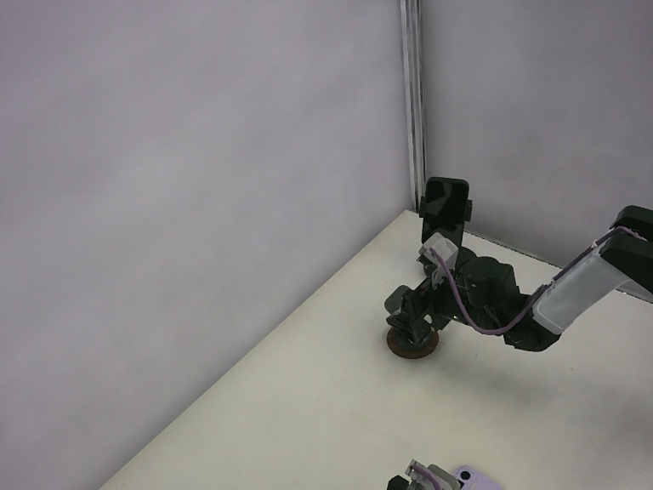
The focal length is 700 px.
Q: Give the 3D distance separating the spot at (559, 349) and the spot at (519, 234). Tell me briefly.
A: ~1.0 ft
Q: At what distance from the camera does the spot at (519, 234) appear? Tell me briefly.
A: Roughly 4.8 ft.
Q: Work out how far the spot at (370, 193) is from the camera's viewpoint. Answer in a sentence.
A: That's 4.7 ft.
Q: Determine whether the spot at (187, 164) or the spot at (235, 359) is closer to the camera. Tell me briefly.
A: The spot at (187, 164), I think.
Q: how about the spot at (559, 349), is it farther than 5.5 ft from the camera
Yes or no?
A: no
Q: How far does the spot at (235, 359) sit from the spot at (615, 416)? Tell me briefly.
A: Just about 2.1 ft.
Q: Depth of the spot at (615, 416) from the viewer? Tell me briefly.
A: 3.6 ft.
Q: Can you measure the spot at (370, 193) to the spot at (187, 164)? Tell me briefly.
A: About 1.7 ft.
